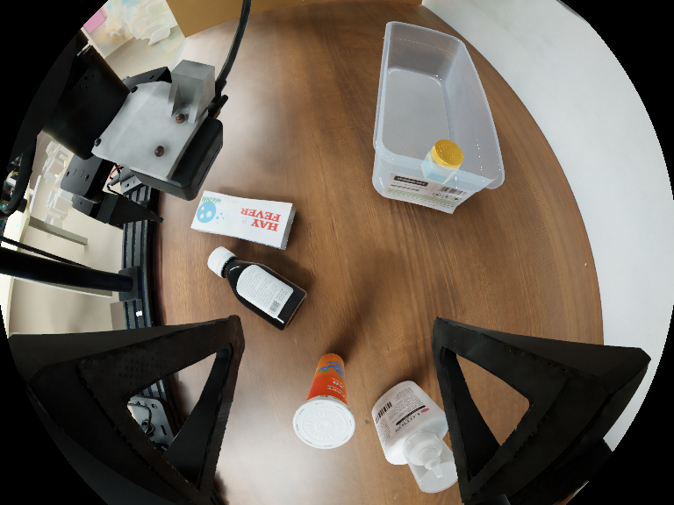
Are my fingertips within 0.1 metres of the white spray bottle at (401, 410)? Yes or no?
No
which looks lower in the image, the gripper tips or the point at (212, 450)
The point at (212, 450) is lower in the image.
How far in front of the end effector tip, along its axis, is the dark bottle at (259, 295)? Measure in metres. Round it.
Estimated 0.13 metres.
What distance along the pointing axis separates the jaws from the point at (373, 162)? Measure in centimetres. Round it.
Close to 23 centimetres.
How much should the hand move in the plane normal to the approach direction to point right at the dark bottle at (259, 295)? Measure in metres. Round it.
It's 0.08 metres to the left and 0.04 metres down in the gripper's frame.
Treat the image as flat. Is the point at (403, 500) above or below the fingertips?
The point at (403, 500) appears below the fingertips in the image.
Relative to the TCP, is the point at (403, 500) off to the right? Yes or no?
Yes
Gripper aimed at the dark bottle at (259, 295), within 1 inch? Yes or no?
No
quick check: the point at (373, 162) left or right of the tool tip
My answer: right.
